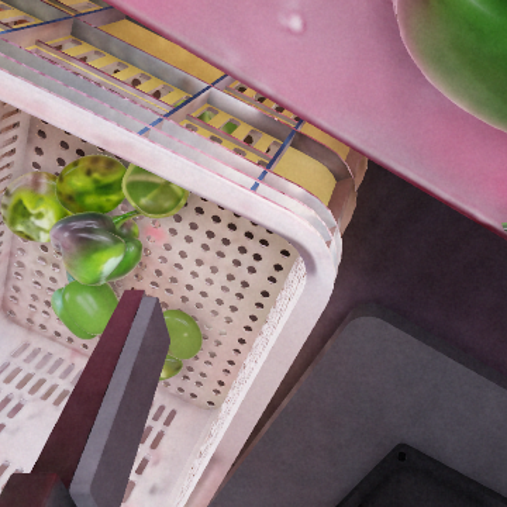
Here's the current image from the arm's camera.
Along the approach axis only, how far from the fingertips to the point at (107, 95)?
About 0.210m, forward only.
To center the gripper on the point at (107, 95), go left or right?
I'd say left.
